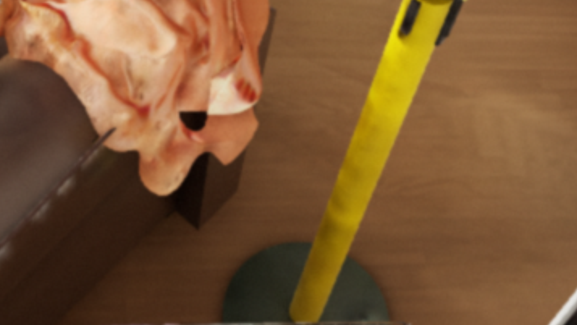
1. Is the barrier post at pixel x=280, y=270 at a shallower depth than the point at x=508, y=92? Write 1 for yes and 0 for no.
1
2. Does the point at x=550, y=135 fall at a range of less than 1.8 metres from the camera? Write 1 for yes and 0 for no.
0
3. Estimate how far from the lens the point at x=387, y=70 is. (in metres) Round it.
As far as I can tell, the point at x=387, y=70 is 1.7 metres from the camera.
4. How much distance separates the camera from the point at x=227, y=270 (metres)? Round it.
The point at x=227, y=270 is at a depth of 2.4 metres.
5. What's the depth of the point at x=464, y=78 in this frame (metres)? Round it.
The camera sees the point at x=464, y=78 at a depth of 2.8 metres.
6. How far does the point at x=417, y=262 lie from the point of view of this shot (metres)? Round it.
The point at x=417, y=262 has a depth from the camera of 2.5 metres.
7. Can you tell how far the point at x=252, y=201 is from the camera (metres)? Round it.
The range from the camera to the point at x=252, y=201 is 2.5 metres.
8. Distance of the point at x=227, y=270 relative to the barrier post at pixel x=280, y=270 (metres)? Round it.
The distance from the barrier post at pixel x=280, y=270 to the point at x=227, y=270 is 0.1 metres.
